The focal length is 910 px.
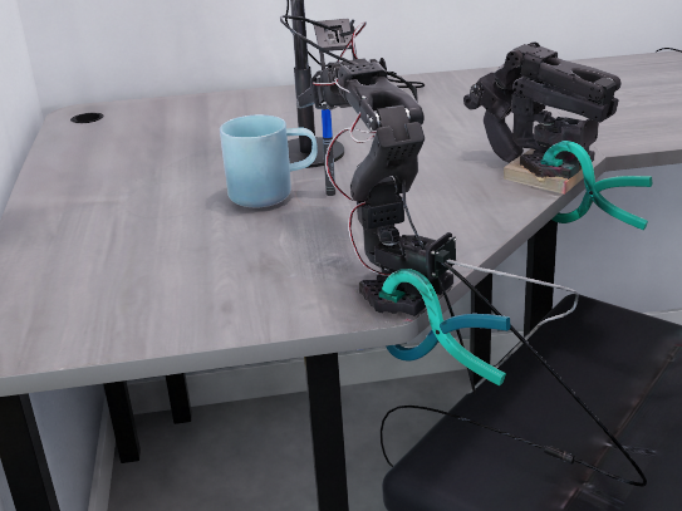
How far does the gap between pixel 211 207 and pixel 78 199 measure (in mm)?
213

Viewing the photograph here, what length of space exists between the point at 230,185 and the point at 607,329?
658mm

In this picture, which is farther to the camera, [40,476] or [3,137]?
[3,137]

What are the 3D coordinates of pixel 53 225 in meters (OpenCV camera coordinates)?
(-0.406, -0.043, 1.308)

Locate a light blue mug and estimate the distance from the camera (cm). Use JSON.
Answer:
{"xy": [255, 153], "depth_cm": 126.5}

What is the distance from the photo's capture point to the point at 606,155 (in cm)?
142.3

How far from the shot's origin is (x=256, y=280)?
113.6cm

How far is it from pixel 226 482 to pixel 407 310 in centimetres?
101.6

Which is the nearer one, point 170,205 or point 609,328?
point 170,205

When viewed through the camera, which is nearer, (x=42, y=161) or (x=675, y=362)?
(x=675, y=362)

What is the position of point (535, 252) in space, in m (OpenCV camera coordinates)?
(0.337, -0.004, 1.562)

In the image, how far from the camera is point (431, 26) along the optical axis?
1.81 meters

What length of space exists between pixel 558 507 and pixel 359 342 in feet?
1.16

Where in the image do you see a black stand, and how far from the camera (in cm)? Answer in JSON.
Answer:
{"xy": [299, 3], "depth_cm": 136.6}

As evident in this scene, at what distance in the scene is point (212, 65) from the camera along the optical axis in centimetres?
178.7

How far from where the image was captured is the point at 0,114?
58.17 inches

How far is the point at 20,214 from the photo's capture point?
1.35 metres

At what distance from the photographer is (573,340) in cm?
145.9

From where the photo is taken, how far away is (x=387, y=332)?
1.03 metres
